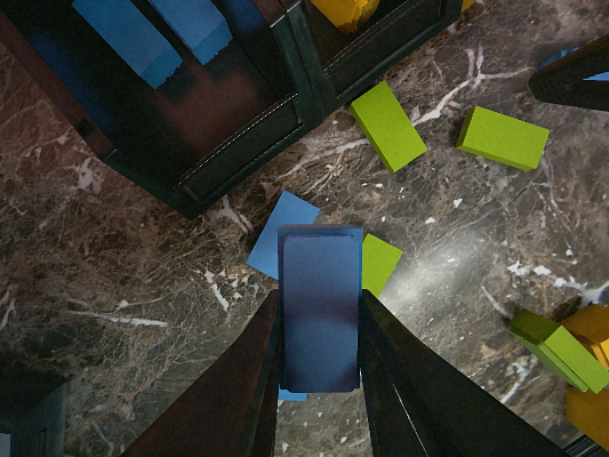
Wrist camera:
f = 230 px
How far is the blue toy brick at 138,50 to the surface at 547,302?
38.9 centimeters.
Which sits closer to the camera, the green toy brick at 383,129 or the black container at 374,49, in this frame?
The black container.
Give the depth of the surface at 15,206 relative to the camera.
19.4 centimeters.
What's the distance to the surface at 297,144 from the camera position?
19.7 centimeters.
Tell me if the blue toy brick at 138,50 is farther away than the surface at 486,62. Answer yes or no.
No.
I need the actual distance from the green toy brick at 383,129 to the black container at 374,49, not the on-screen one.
5.2 centimeters.
